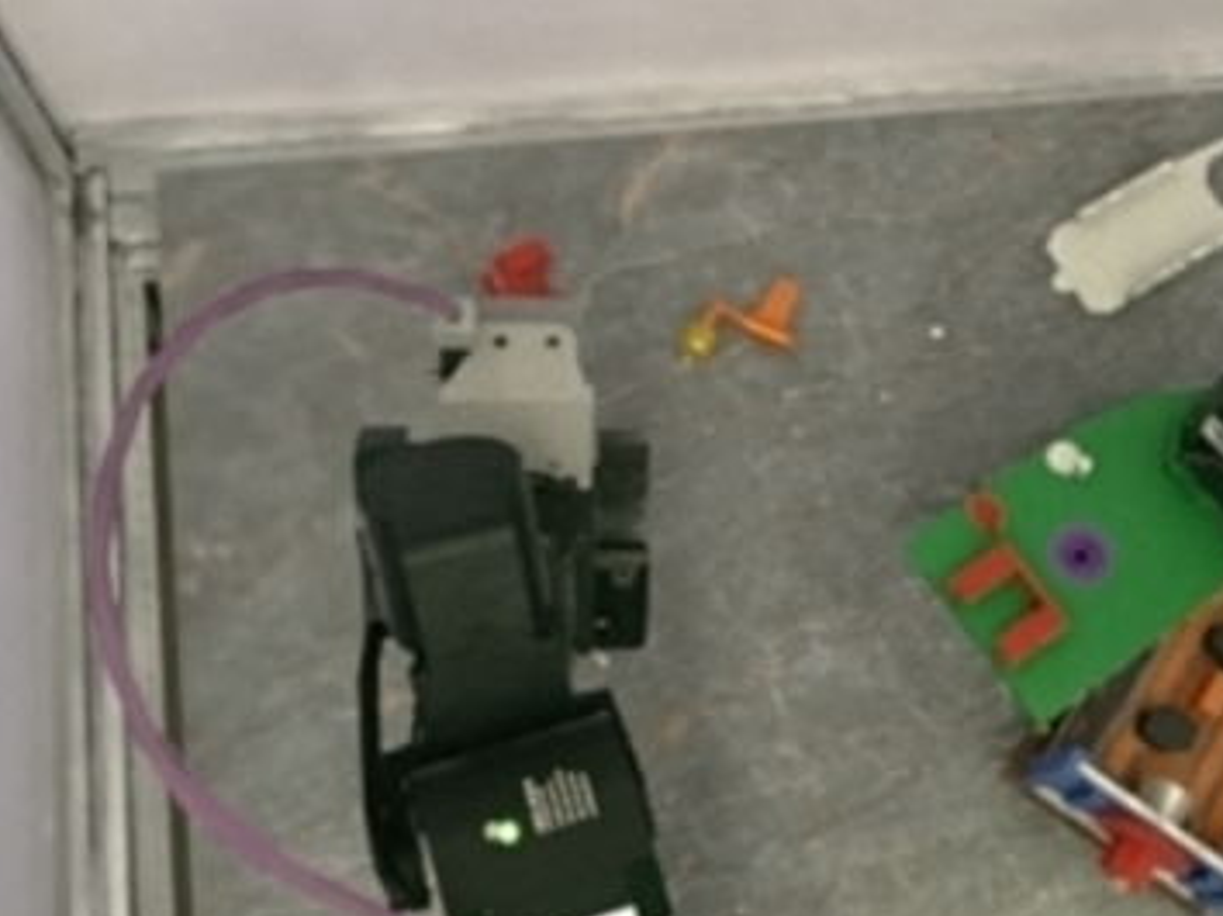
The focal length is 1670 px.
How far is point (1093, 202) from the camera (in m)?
1.092
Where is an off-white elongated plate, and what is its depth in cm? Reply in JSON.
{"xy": [1159, 243], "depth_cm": 108.7}
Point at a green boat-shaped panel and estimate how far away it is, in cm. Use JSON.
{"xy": [1103, 492], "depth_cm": 86.5}
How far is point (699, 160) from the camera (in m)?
1.059
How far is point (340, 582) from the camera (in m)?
0.950
